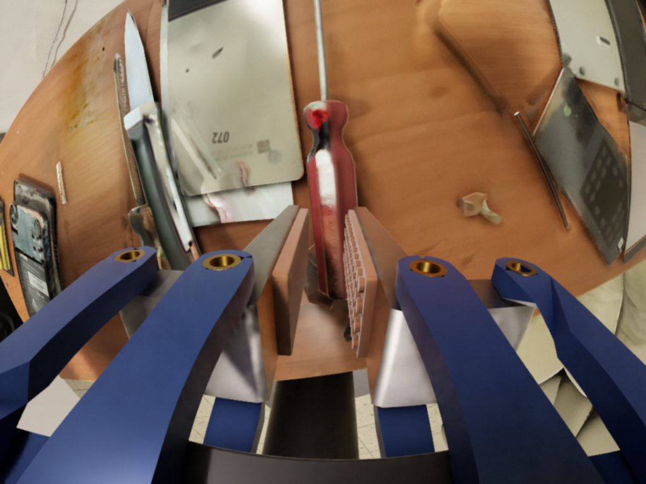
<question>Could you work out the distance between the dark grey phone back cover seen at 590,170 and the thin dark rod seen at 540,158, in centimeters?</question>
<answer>5.0 cm</answer>
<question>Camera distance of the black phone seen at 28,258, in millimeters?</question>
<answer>146 mm</answer>
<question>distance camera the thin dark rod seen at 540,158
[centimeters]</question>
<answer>12.2 cm</answer>
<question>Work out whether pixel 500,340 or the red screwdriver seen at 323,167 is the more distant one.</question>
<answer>The red screwdriver seen at 323,167</answer>
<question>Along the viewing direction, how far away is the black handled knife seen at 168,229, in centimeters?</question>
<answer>12.9 cm</answer>
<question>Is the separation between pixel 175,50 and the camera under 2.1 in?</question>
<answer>Nope</answer>
